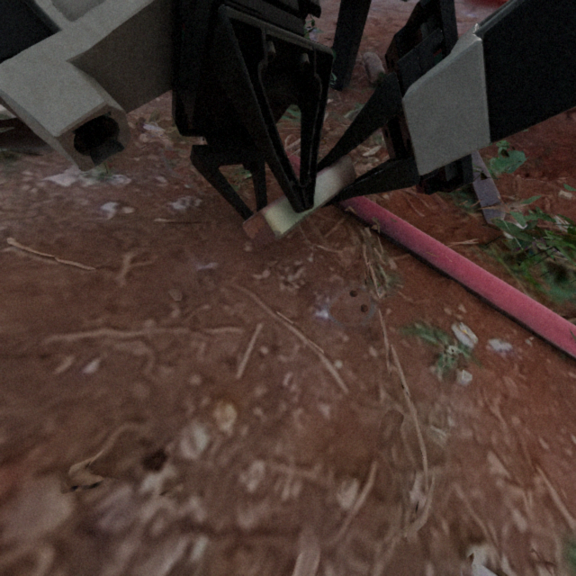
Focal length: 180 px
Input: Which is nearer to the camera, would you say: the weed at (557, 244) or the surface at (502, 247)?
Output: The weed at (557, 244).
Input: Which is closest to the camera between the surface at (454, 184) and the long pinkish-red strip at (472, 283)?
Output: The surface at (454, 184).
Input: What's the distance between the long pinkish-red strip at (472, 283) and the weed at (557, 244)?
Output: 11cm.
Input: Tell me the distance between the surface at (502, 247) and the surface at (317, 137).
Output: 31cm.
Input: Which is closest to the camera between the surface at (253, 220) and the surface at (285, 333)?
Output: The surface at (253, 220).
